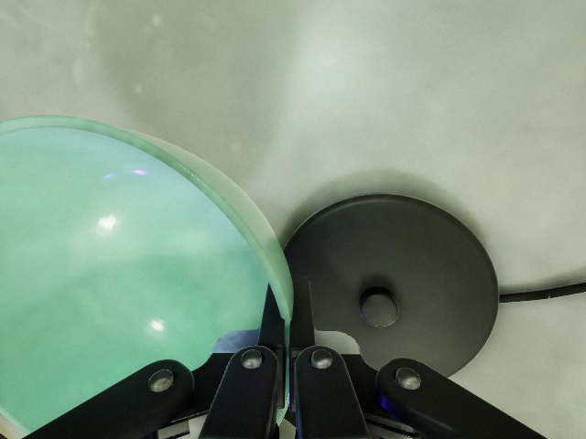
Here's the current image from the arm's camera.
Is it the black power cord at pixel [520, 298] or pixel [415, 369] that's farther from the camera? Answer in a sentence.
Of the black power cord at pixel [520, 298] and pixel [415, 369], the more distant from the viewpoint is the black power cord at pixel [520, 298].

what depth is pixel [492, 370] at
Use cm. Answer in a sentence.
Pixel [492, 370] appears at a camera distance of 21.2 centimetres.

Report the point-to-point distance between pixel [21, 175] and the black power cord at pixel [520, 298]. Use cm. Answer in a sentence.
The straight-line distance between pixel [21, 175] and the black power cord at pixel [520, 298] is 29.0 centimetres.

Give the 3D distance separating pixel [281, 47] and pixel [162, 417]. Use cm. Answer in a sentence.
A string stretched from pixel [281, 47] to pixel [162, 417] would measure 21.2 centimetres.

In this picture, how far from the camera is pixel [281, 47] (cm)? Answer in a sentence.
Pixel [281, 47] lies at roughly 19.1 centimetres from the camera.

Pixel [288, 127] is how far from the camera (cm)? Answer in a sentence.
Relative to the camera, pixel [288, 127] sits at a depth of 20.2 centimetres.

